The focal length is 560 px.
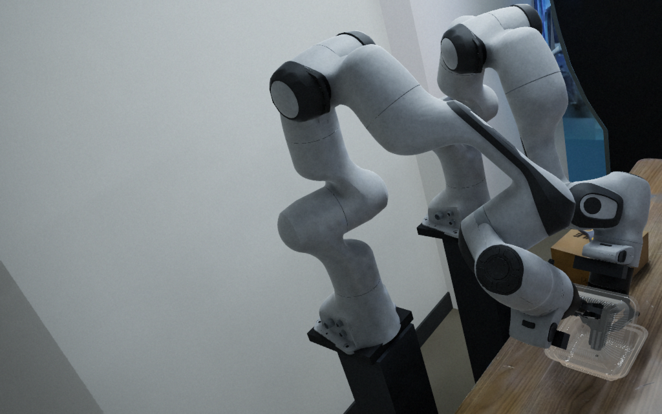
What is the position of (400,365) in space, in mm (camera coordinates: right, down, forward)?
(165, 377, 1334)

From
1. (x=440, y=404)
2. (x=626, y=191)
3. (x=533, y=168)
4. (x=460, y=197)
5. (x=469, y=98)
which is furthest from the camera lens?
(x=440, y=404)

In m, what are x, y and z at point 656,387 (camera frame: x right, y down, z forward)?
(0.588, 0.325, 1.016)

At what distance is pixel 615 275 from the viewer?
1.037 metres

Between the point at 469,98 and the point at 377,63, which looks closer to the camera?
the point at 377,63

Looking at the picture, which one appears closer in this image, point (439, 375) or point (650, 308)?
point (650, 308)

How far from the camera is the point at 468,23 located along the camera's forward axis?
1.152 meters

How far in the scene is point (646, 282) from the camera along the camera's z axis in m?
1.253

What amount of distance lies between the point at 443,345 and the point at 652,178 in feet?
3.945

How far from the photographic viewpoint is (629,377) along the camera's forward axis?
1049mm

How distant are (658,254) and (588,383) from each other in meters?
0.441

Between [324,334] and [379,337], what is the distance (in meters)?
0.153

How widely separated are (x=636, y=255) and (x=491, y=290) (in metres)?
0.456

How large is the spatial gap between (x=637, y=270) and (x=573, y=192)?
353 mm

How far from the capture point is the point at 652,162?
1680 millimetres

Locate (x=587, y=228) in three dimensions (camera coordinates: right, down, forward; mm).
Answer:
(493, 42, 1082)

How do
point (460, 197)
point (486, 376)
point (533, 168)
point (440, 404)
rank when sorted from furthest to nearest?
1. point (440, 404)
2. point (460, 197)
3. point (486, 376)
4. point (533, 168)

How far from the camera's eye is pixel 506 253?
2.588 feet

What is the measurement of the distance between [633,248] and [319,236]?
1.984 ft

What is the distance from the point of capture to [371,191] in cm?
117.6

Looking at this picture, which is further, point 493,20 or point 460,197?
point 460,197

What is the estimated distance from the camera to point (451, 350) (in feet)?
8.037

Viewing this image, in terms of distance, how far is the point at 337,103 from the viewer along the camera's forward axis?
93.5 centimetres
